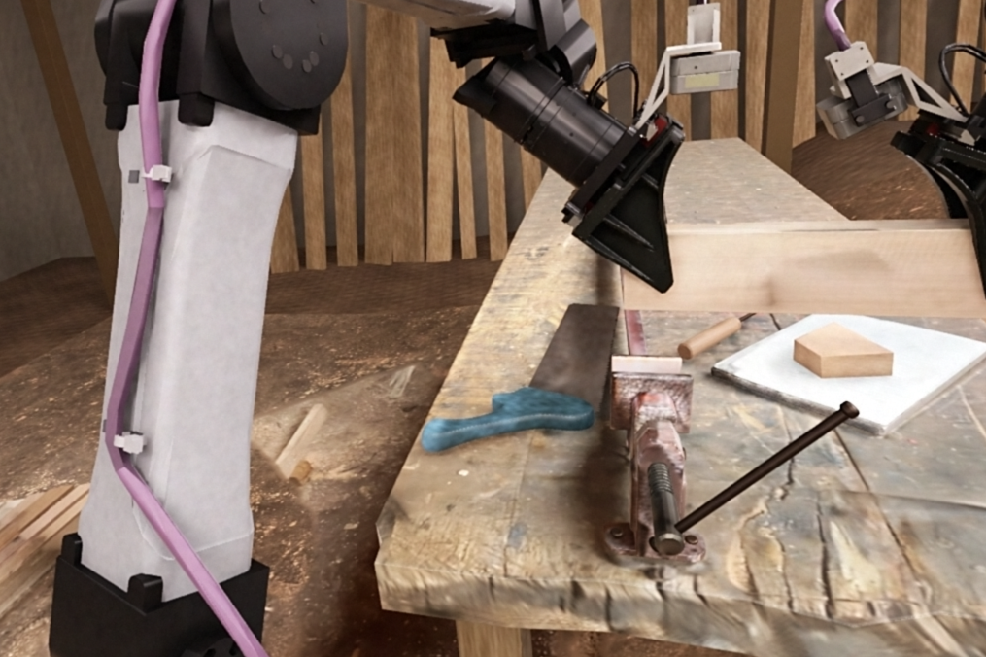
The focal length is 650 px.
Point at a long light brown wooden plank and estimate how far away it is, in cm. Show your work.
Location: (802, 281)
Edge pixels: (826, 314), (828, 220)
Size in pixels = √((828 - 826)² + (314 - 220)²) = 94 px
Real size ≈ 6.7 cm
Distance from the camera = focal length × real size / size in pixels = 650 × 6.7 / 94 = 46.3 cm
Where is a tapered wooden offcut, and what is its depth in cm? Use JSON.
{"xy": [836, 355], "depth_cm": 63.6}
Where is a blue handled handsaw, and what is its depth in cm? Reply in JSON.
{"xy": [582, 333], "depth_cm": 84.8}
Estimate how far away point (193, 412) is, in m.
0.264
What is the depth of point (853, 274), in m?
0.456
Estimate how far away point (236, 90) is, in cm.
25.1
